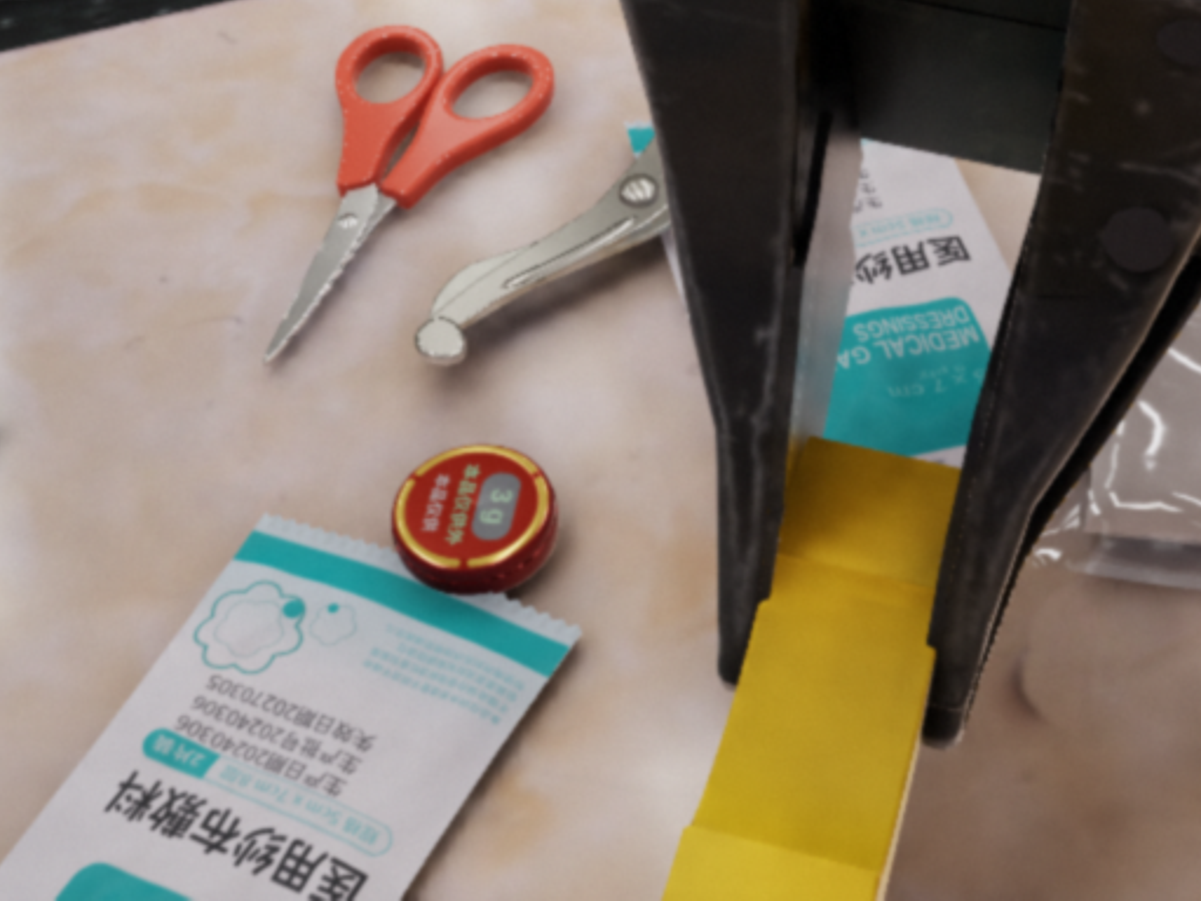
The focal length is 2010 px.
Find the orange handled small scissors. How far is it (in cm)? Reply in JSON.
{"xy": [430, 156], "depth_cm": 38.8}
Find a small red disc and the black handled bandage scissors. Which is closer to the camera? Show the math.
Small red disc: pixel (449, 522), depth ≈ 32.3 cm
Black handled bandage scissors: pixel (618, 231), depth ≈ 36.5 cm
Compare the depths: 32.3 < 36.5
Answer: small red disc
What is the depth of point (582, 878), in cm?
29.0
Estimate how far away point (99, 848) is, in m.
0.292
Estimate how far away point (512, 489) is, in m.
0.327
